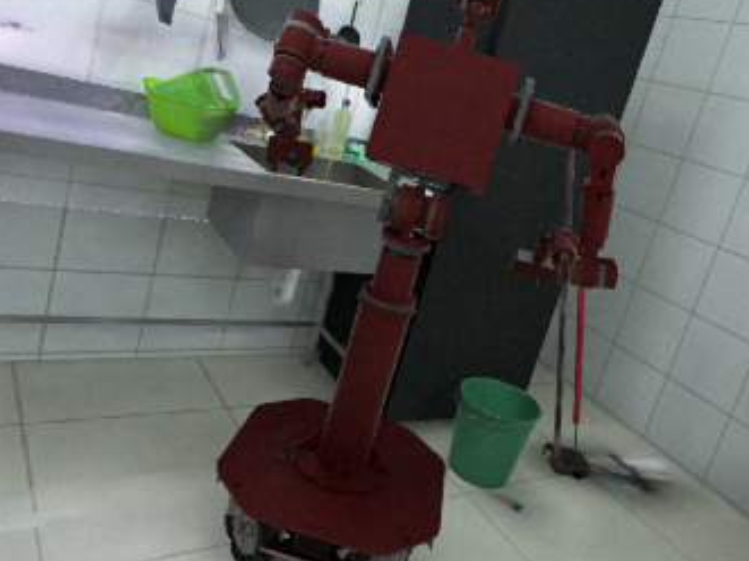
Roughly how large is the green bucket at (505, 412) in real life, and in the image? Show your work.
Physical span ≈ 37.2 cm
Opposite edges: (461, 479), (508, 384)
Span in pixels = √((508 - 461)² + (479 - 384)²) = 106 px
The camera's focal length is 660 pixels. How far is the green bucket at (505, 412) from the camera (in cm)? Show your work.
Distance from the camera = focal length × physical span / span in pixels = 660 × 37.2 / 106 = 231.6 cm
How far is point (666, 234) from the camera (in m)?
2.92
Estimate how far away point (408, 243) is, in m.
1.53
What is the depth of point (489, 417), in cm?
212.4
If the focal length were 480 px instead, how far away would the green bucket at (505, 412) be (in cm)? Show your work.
Distance from the camera = focal length × physical span / span in pixels = 480 × 37.2 / 106 = 168.5 cm
